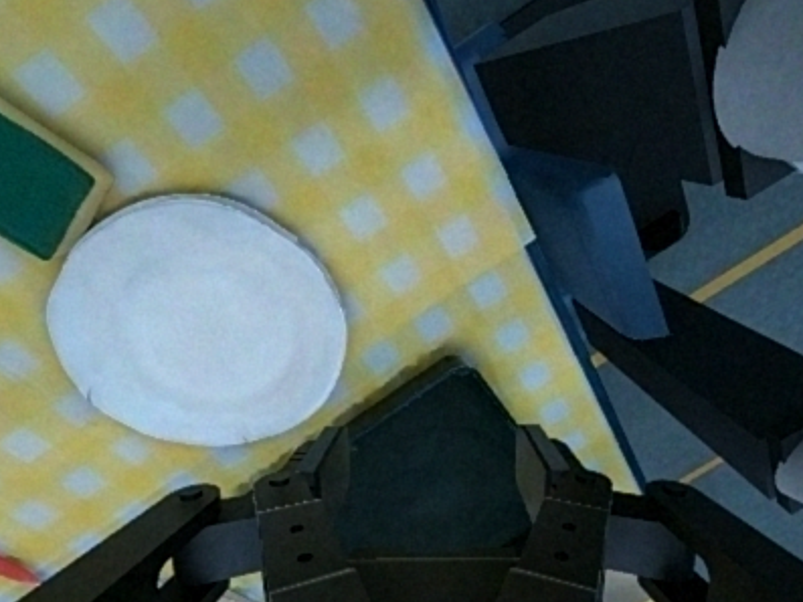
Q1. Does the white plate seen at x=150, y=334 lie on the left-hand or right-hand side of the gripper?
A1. Left

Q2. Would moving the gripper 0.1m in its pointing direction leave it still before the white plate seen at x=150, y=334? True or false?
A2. True

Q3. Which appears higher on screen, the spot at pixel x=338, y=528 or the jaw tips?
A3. The jaw tips

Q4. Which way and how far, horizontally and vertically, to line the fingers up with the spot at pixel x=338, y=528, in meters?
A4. 0.099m left, 0.217m down

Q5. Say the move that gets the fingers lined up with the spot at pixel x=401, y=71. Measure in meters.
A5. 0.020m left, 0.187m up

